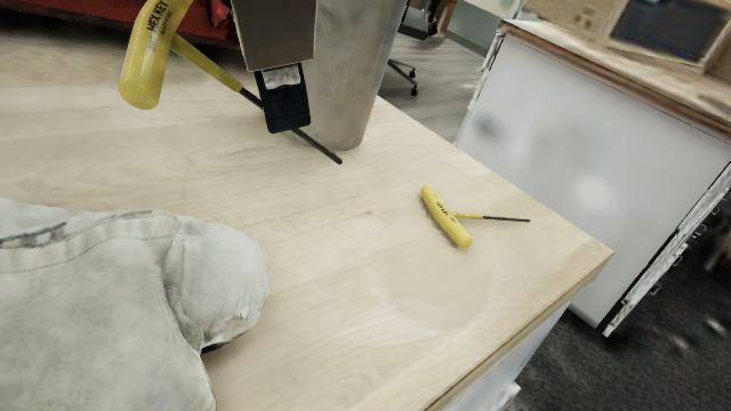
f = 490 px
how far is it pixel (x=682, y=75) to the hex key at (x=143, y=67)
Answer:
about 2005 millimetres
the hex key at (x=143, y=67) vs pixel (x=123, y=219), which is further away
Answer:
pixel (x=123, y=219)
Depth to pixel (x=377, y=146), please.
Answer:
about 519 millimetres
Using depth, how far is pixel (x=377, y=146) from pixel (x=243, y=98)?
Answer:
about 152 millimetres
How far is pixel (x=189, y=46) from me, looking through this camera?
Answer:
about 206 millimetres
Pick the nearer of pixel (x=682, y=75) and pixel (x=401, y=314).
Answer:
pixel (x=401, y=314)
